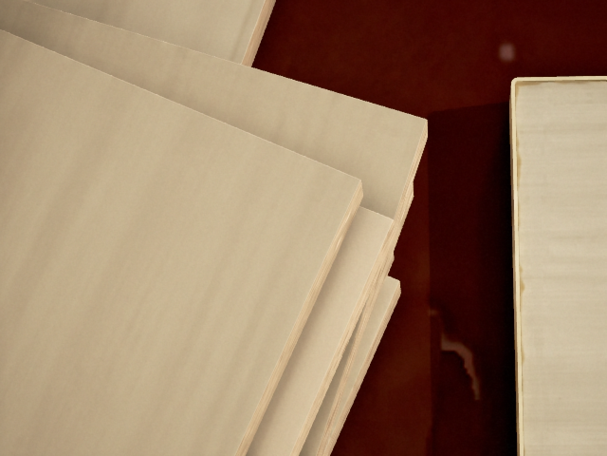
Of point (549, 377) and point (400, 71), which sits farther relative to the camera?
point (400, 71)

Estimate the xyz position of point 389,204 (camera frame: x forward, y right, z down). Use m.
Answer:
(0.645, 0.024, -0.007)

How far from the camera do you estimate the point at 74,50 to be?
66.2 cm

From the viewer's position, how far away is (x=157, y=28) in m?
0.716

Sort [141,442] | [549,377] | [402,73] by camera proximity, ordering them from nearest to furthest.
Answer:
[141,442] → [549,377] → [402,73]

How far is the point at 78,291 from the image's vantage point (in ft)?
1.998

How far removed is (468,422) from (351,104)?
11.1 cm

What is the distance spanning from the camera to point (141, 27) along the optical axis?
71.6 centimetres

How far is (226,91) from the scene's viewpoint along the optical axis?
0.656m

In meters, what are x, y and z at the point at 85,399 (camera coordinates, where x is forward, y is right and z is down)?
(0.602, -0.058, 0.045)

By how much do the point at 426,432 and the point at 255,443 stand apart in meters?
0.098

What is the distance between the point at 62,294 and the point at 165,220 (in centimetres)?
3.4

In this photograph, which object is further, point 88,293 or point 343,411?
point 343,411

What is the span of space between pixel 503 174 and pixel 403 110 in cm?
3.8

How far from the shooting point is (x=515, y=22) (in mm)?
727

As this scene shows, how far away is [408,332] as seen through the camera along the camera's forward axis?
704 mm

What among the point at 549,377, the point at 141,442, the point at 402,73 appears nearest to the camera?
the point at 141,442

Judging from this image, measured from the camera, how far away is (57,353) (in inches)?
23.83

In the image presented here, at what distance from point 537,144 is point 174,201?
13.5 centimetres

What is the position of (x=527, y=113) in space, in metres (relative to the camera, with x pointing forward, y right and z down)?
(0.697, 0.069, -0.035)

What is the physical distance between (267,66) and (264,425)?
15.5 centimetres

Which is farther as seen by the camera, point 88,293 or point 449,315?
point 449,315

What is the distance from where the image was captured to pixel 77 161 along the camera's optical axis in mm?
618
